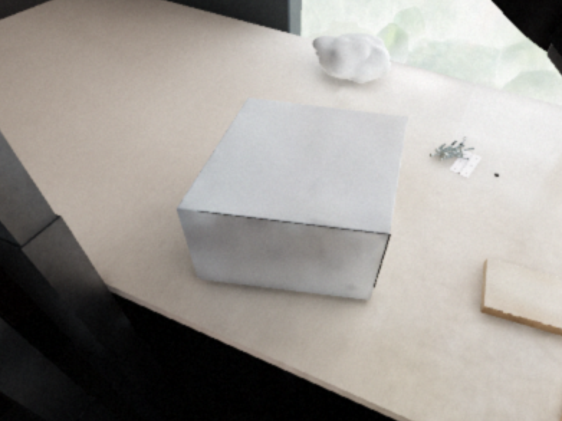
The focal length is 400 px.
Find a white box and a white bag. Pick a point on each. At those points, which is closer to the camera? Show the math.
White box: pixel (302, 178), depth ≈ 45.0 cm
White bag: pixel (355, 66), depth ≈ 81.7 cm
Compare the depths: 45.0 < 81.7
Answer: white box
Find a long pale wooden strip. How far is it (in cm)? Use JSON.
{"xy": [522, 290], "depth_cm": 51.9}
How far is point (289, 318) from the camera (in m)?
0.48
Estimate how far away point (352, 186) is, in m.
0.45
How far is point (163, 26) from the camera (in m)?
0.95
